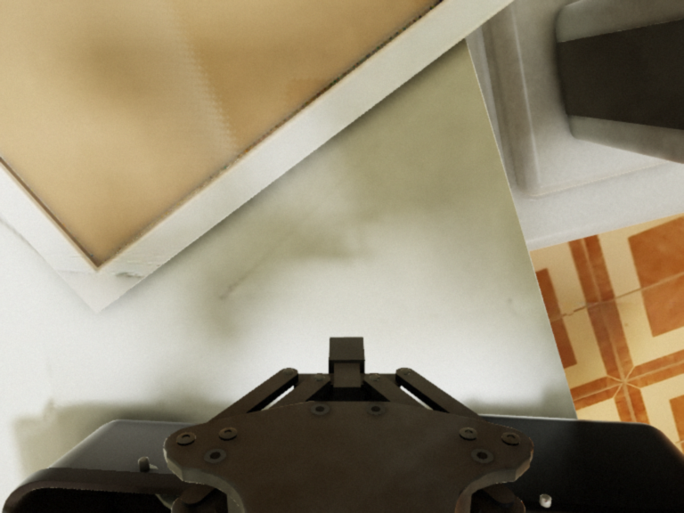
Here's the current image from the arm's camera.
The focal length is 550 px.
1. which one is more distant the surface at (381, 97) or the surface at (131, 498)
Answer in JSON.
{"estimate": "surface at (131, 498)"}
2. How far is the surface at (152, 236) from me, looking through this camera? Measure in m. Answer in JSON.
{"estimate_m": 0.31}
3. Find the depth of the surface at (336, 69). Measure in m. Answer in JSON.
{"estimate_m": 0.29}
